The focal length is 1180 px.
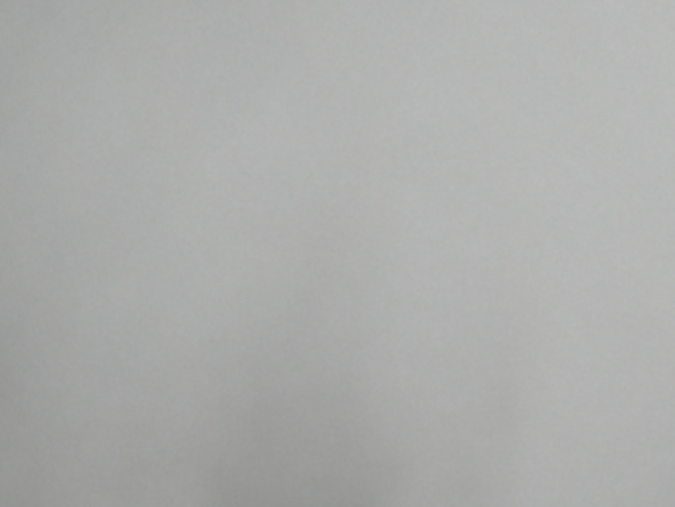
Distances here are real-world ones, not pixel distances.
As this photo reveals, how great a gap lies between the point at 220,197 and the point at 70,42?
33 millimetres

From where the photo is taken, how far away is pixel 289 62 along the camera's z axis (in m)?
0.18

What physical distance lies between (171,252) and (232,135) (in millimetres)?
21

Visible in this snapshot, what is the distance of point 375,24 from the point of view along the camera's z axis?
7.17 inches

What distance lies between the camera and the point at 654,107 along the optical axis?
18.1cm

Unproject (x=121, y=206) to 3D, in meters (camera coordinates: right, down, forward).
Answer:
(-0.034, -0.007, 0.186)

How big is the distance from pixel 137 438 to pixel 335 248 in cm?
4.4

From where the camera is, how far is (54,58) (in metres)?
0.18

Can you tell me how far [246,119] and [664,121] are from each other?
0.06m

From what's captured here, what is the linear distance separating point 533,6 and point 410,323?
0.171 ft

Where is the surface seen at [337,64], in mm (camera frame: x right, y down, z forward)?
(0, -29, 183)

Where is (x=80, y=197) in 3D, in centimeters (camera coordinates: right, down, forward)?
(-4.0, -0.9, 18.6)

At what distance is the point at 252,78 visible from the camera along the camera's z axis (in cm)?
18.3

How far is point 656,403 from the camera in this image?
0.18 m

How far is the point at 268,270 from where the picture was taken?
18.5 cm

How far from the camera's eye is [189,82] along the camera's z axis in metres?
0.18

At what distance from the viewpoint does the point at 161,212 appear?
0.608 feet

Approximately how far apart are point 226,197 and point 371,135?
0.02 meters
